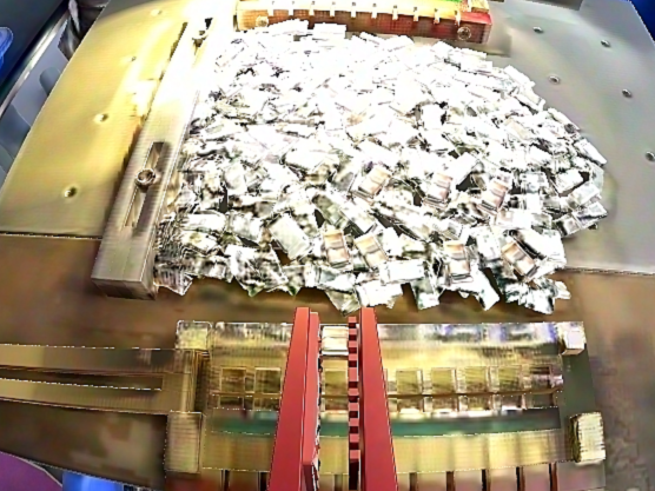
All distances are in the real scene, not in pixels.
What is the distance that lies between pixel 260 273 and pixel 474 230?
0.273 feet

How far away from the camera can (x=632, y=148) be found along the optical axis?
230 millimetres

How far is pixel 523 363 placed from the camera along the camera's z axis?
0.16m

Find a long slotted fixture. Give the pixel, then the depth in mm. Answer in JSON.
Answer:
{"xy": [447, 7], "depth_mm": 264}

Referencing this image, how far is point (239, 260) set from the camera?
0.18m

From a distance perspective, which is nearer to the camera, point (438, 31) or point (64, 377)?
point (64, 377)

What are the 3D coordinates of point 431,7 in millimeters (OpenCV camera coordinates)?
(59, -138, 262)

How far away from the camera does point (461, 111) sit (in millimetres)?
217

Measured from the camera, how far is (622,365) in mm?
173

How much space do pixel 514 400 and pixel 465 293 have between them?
0.05 m

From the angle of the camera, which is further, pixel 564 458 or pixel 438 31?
pixel 438 31

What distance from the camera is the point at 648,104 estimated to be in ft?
0.81

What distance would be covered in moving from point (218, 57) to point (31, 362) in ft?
0.57

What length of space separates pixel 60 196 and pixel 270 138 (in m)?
0.11

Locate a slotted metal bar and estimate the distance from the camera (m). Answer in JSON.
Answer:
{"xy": [151, 157], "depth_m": 0.210}

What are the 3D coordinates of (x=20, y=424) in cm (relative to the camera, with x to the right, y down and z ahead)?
(-12.4, 7.0, 16.5)

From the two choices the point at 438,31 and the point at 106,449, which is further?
the point at 438,31

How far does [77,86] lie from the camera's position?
26.1cm

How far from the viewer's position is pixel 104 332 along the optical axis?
0.608 feet
